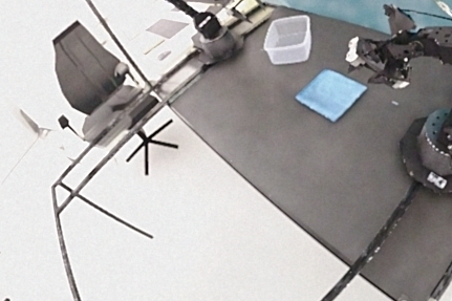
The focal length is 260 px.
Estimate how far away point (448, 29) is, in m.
0.331
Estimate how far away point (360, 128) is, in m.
0.650
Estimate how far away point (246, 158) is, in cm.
70.7
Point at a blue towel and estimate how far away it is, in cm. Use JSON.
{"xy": [324, 99], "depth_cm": 74.1}
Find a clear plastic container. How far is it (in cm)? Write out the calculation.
Position in the image: (288, 37)
Endpoints: (265, 41), (310, 38)
Apparent size = √((310 − 265)² + (41 − 38)²) = 45 px
Physical size ≈ 16.1 cm
Depth = focal length × physical size / apparent size = 260 × 16.1 / 45 = 93.0 cm
